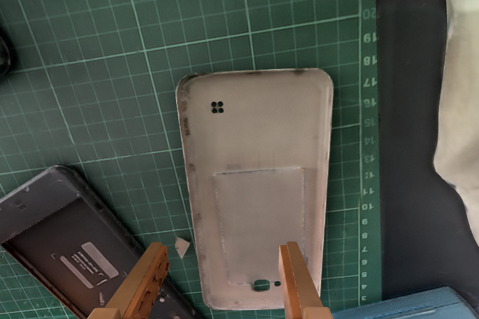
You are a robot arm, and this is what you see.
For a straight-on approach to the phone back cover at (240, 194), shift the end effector one centimetre to the right and one centimetre up.
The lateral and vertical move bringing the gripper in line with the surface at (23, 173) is twelve centimetres to the left and two centimetres up.
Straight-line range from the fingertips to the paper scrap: six centimetres.
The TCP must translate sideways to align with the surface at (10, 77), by eleven centimetres to the left.
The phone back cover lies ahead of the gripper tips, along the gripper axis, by four centimetres.
